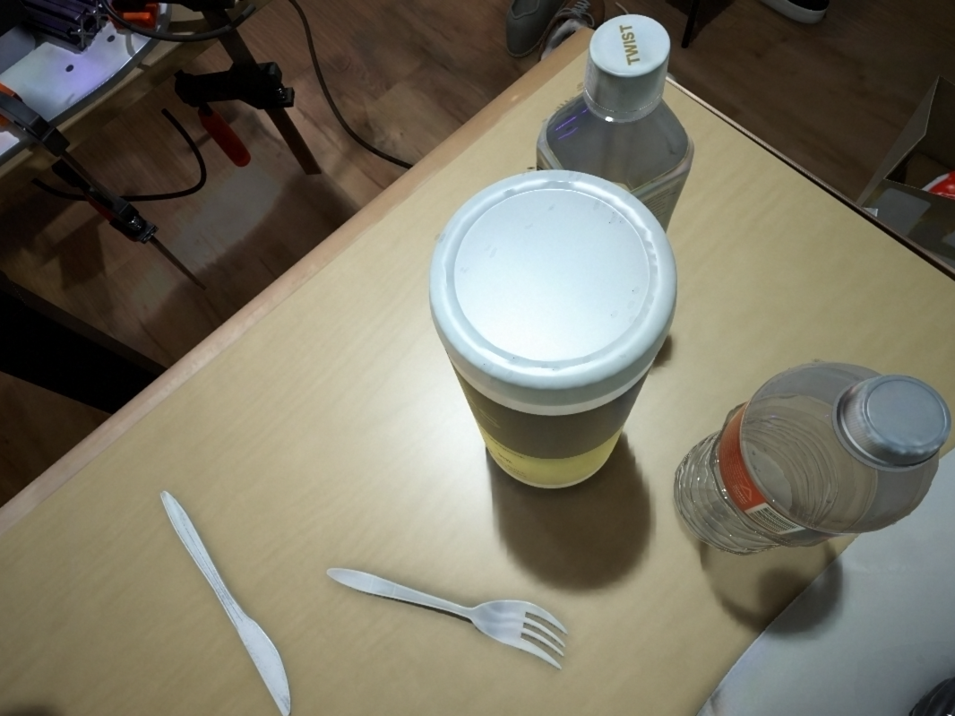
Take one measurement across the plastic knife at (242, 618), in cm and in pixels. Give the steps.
True size ≈ 15.2 cm
Endpoints: (169, 493), (290, 699)
Apparent size = √((290 − 169)² + (699 − 493)²) = 239 px
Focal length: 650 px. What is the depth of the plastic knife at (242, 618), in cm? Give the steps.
Depth = focal length × true size / apparent size = 650 × 15.2 / 239 = 41.3 cm
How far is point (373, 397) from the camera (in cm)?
44.1
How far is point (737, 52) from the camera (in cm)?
139.0
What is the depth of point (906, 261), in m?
0.418
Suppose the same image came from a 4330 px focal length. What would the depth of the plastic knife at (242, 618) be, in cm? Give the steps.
Depth = focal length × true size / apparent size = 4330 × 15.2 / 239 = 275.4 cm
